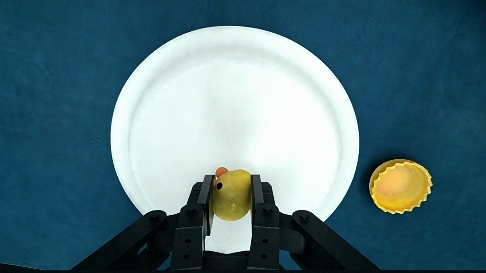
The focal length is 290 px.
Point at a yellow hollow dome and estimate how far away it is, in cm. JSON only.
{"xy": [395, 183], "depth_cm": 24.5}
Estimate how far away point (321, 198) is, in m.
0.23
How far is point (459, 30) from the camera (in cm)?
20.7
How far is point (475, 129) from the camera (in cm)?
23.4
